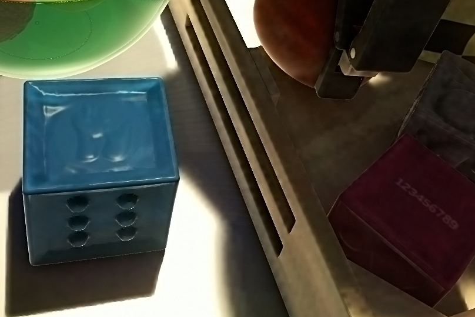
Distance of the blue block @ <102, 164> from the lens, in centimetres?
23.1 cm

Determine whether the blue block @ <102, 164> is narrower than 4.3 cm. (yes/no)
No

